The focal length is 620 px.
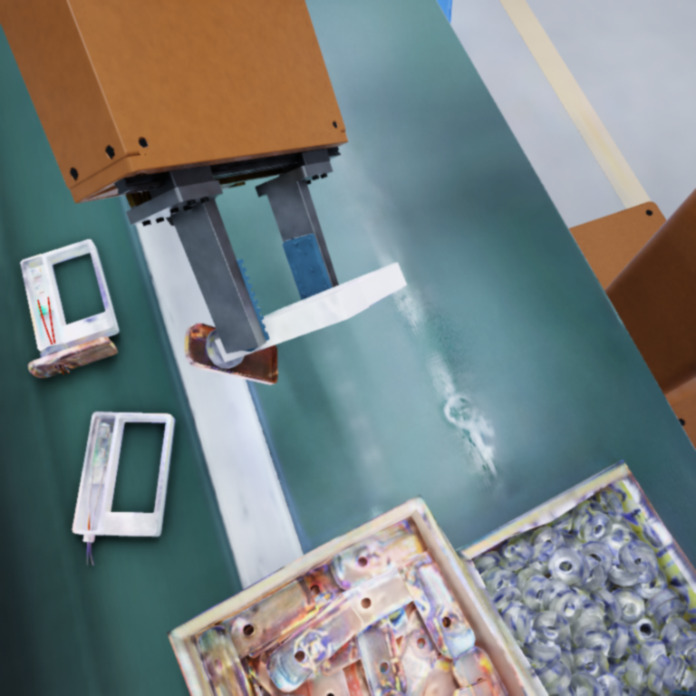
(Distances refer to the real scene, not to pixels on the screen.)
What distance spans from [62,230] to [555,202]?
1159mm

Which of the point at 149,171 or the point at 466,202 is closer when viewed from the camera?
the point at 149,171

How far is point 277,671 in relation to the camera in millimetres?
364

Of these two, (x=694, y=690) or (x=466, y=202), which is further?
(x=466, y=202)

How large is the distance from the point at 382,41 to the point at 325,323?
0.43m

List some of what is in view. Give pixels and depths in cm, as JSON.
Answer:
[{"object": "metal strip", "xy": [301, 604], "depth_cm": 37.4}, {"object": "ring", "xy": [584, 533], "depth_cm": 40.5}]

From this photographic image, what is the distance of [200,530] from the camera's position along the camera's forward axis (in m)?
0.44

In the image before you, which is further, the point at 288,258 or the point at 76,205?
the point at 76,205

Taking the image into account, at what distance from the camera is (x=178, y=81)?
26.3cm

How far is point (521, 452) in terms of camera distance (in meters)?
0.46

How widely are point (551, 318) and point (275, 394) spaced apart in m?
0.23

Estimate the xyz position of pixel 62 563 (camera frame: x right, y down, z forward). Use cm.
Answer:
(-19.9, 15.0, 43.3)

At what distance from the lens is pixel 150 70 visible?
0.25 metres

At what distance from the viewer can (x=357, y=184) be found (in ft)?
1.76

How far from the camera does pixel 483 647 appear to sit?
386mm

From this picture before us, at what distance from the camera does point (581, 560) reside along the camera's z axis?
39.6cm

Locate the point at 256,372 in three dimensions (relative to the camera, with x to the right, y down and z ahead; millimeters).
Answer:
(-52, 14, 355)

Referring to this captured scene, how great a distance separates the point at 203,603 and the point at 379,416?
178mm
